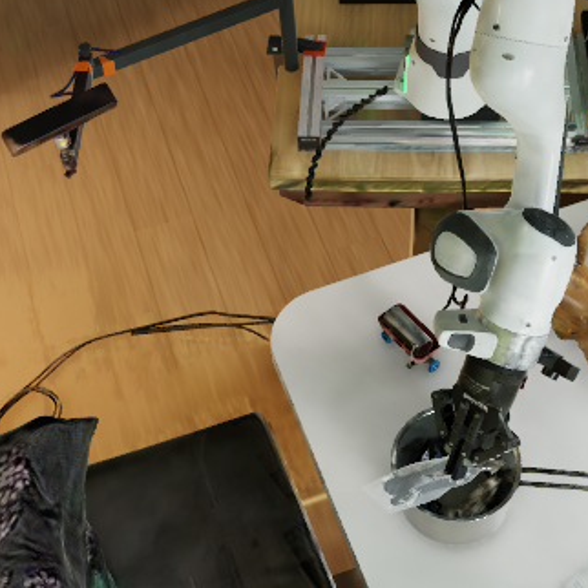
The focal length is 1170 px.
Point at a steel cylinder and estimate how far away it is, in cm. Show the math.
Position in the image: (424, 342)
Opposite edges: (387, 310), (427, 350)
Apparent size = √((427 - 387)² + (350 - 310)²) = 57 px
Real size ≈ 8.5 cm
Distance from the camera = focal length × real size / apparent size = 1170 × 8.5 / 57 = 174.5 cm
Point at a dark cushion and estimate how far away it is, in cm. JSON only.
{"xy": [6, 499], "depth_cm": 169.7}
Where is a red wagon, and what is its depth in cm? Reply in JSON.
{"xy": [426, 360], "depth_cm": 175.6}
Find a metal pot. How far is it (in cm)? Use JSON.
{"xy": [488, 517], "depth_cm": 153.2}
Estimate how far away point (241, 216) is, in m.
2.943
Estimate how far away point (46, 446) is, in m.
1.755
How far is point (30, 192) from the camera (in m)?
3.061
